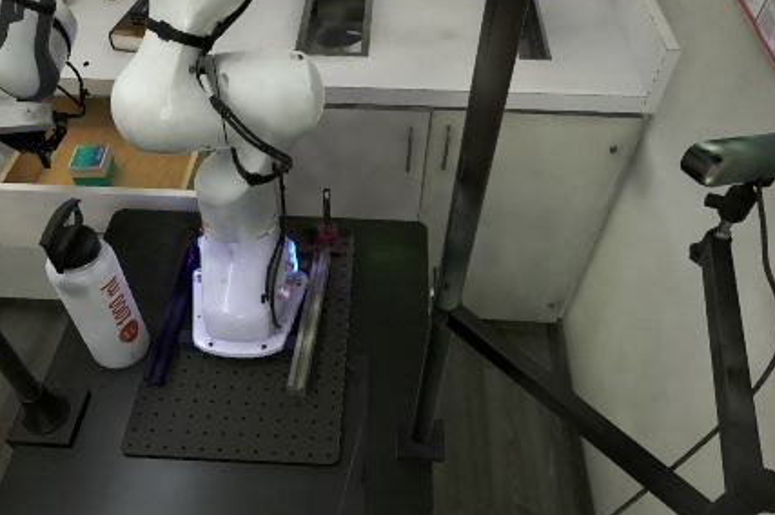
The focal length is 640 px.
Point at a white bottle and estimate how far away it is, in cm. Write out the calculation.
Pixel: (115, 347)
Endpoints: (71, 319), (131, 293)
Size in the image = √((131 − 71)² + (319 − 293)²) = 65 px
Physical size ≈ 8.8 cm
Distance = focal length × physical size / size in the image = 640 × 8.8 / 65 = 86.6 cm
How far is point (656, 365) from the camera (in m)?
1.26
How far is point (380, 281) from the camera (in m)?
1.09
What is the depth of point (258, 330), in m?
0.94
